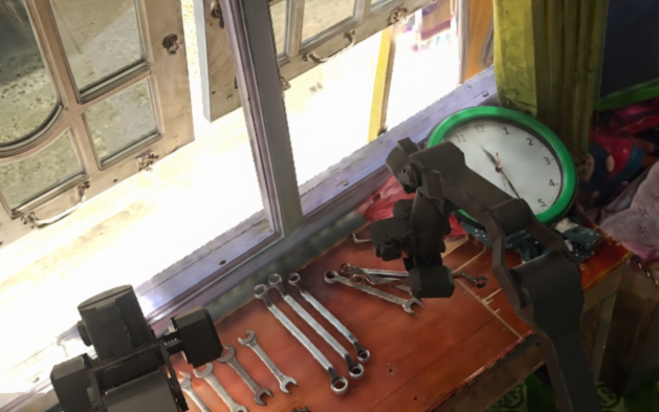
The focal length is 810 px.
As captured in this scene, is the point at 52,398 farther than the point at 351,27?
No

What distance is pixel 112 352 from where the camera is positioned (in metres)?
0.79

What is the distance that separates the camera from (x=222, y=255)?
4.390ft

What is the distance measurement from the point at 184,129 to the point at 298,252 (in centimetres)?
29.8

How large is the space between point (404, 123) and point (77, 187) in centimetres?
60.2

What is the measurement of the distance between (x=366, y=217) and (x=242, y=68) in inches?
17.50

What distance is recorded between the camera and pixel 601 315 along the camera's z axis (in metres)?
1.51

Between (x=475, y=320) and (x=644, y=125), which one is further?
(x=644, y=125)

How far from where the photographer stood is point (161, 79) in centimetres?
129.4

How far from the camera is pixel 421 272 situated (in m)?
1.20

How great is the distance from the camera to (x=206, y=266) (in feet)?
4.35

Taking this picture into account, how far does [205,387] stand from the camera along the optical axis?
1260mm

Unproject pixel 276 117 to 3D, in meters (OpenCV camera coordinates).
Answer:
(-0.078, -0.128, 1.184)

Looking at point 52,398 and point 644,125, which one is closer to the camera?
point 52,398

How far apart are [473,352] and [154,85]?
65.6 cm

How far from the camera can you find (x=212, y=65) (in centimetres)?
137.1

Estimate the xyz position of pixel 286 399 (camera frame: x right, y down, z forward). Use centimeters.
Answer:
(-6.5, 29.4, 123.5)
